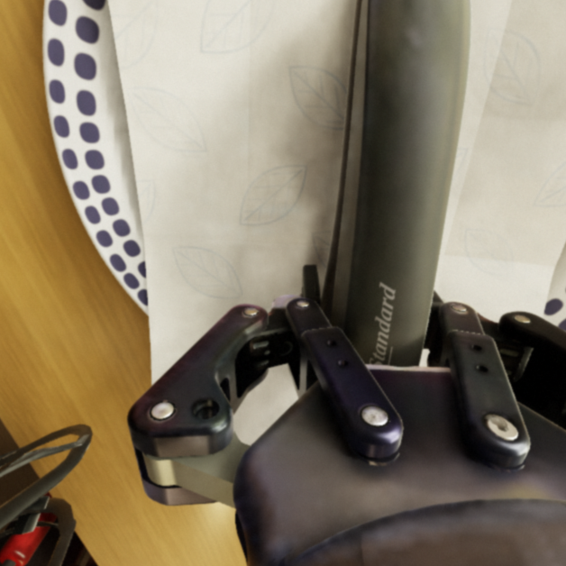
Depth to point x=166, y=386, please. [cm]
8.8 centimeters
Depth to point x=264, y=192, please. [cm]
16.0 centimeters
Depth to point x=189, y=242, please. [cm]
16.7 centimeters
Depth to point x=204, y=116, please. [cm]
14.4 centimeters
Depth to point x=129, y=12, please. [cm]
12.5 centimeters
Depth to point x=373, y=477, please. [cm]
6.9 centimeters
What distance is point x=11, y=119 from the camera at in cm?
15.8 centimeters
